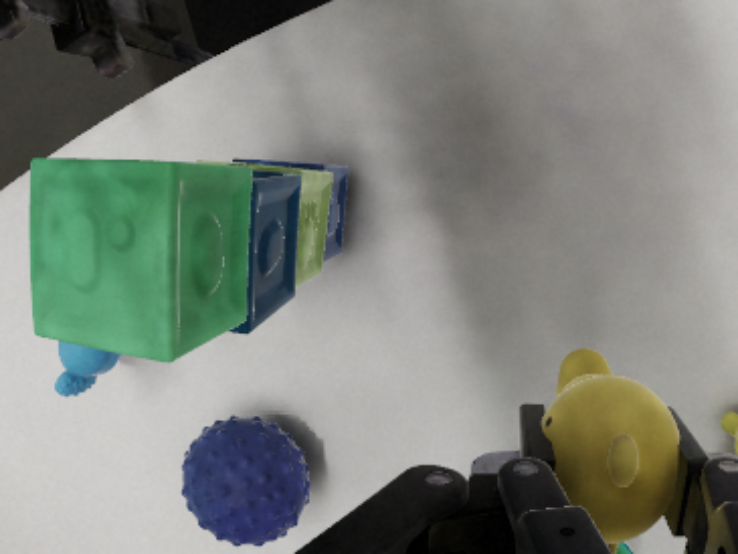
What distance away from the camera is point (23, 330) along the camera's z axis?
1.414 ft

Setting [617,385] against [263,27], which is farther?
[263,27]

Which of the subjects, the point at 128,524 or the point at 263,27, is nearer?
the point at 128,524

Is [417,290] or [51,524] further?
[51,524]

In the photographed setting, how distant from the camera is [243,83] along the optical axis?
357mm

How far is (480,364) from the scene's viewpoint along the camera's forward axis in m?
0.35

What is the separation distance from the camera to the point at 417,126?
0.34 metres

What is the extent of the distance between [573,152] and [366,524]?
11.09 inches

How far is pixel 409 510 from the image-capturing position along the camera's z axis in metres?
0.10

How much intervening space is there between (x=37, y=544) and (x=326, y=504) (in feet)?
1.11

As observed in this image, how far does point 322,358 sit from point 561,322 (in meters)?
0.15

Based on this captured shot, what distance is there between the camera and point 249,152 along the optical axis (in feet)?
1.19

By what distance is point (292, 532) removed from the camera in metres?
0.41

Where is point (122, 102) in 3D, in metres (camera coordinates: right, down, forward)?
(-0.496, -0.337, 1.044)

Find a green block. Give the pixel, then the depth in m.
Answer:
(176, 278), 0.153 m

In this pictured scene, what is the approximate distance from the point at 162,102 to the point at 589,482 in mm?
358

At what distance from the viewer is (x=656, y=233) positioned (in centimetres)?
31.8

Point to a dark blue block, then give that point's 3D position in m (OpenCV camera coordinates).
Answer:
[269,249], at (-0.038, -0.010, 0.219)

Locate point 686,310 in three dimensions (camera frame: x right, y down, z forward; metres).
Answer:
(0.196, 0.021, 0.321)

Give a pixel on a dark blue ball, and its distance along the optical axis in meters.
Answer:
[255, 478], 0.320 meters
